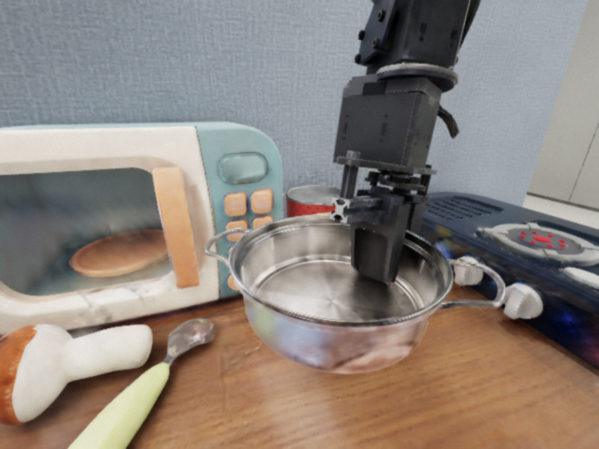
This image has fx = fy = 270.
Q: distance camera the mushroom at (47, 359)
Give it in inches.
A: 5.9 inches
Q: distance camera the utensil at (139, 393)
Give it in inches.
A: 6.1 inches
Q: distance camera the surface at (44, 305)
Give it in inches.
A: 8.1 inches
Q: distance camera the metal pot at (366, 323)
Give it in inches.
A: 3.4 inches
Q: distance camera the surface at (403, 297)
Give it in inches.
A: 5.7 inches
